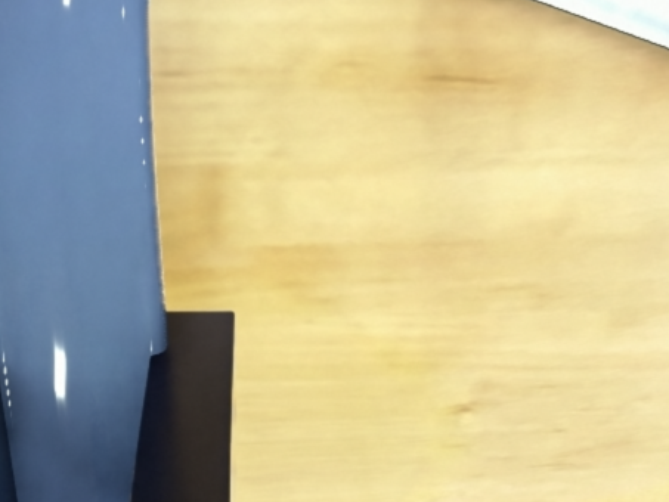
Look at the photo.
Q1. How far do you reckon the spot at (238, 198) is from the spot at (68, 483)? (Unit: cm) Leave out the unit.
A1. 15.2

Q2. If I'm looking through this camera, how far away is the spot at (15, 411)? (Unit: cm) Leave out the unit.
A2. 9.5

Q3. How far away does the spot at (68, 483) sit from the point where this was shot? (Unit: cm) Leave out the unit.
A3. 10.1

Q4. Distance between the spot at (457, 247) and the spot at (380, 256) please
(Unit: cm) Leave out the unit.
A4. 1.9

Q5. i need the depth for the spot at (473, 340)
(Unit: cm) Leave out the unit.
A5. 29.5

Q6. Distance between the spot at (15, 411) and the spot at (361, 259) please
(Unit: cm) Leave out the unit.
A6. 17.7

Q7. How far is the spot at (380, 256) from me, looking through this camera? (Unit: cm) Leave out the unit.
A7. 26.8

